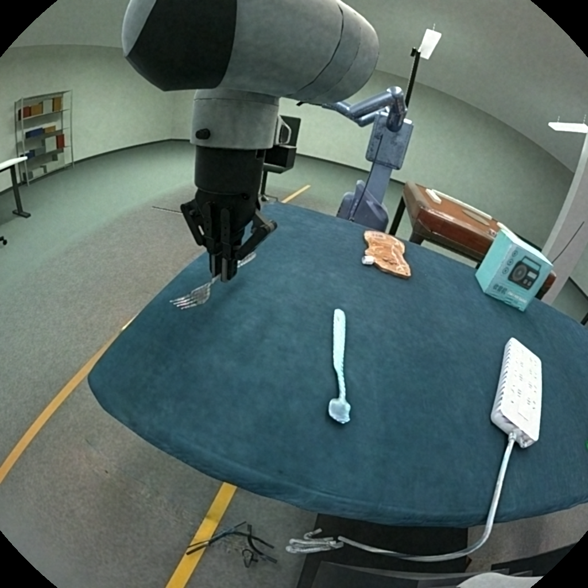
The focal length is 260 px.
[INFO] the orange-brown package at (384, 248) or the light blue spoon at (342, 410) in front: the light blue spoon
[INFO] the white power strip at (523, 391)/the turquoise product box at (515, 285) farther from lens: the turquoise product box
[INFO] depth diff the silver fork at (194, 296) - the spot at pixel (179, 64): 225 mm
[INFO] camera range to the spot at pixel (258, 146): 215 mm
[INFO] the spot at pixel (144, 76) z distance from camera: 91 mm
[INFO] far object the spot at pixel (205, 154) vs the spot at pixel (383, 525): the spot at pixel (383, 525)
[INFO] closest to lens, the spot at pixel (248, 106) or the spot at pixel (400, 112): the spot at pixel (248, 106)
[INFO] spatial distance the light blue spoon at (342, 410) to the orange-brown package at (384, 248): 453 mm
